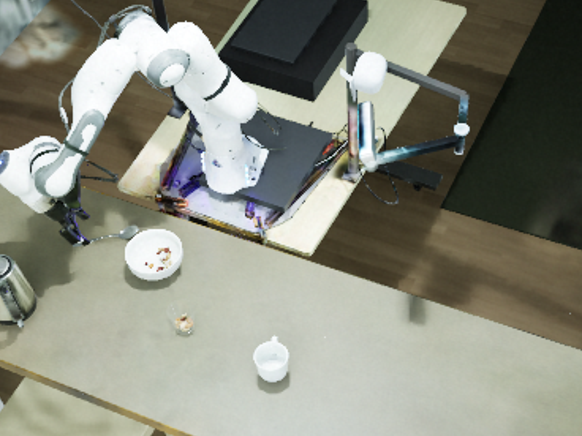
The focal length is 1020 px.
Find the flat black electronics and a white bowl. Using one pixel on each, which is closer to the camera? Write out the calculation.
Flat black electronics: pixel (288, 13), depth ≈ 343.8 cm
White bowl: pixel (139, 250), depth ≈ 293.2 cm
Comparison: 293.2 < 343.8
Closer: white bowl
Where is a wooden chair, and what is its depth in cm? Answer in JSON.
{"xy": [86, 428], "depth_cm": 299.2}
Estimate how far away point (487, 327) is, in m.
2.74
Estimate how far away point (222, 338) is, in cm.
277.5
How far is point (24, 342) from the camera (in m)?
2.81
